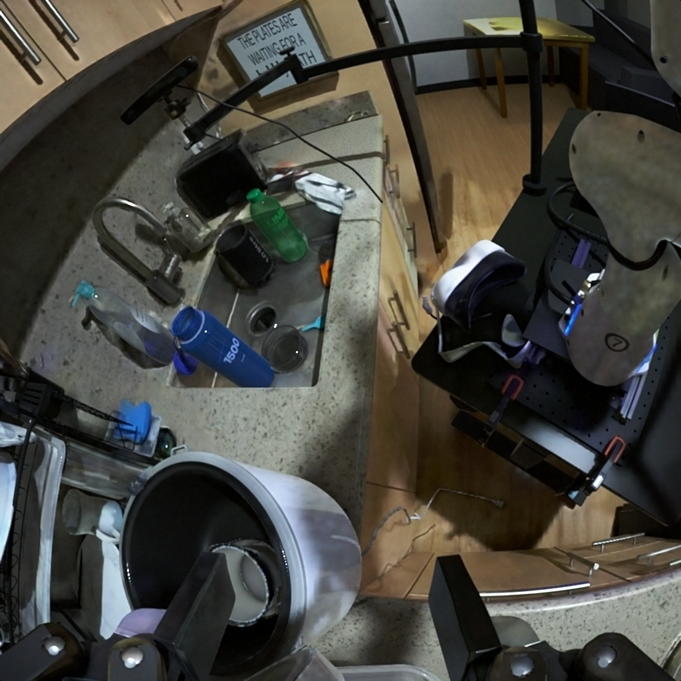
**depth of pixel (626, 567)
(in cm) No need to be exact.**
38 centimetres

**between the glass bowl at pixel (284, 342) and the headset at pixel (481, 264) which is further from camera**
The glass bowl

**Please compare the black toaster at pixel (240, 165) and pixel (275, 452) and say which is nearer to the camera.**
Pixel (275, 452)

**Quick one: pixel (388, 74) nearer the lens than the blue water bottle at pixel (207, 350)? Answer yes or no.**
No

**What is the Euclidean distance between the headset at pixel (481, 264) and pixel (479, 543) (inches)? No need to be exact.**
41 inches

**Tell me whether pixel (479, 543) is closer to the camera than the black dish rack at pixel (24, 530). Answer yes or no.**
No

